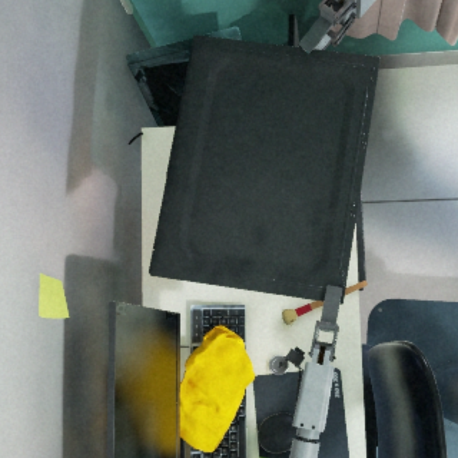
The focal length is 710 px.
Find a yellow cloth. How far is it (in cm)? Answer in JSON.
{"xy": [215, 367], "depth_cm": 152.6}
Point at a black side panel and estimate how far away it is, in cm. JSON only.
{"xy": [289, 171], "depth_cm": 111.4}
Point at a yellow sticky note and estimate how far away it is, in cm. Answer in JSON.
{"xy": [52, 302], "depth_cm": 126.8}
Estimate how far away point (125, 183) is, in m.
1.789
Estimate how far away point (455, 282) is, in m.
2.331
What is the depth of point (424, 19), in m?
1.897
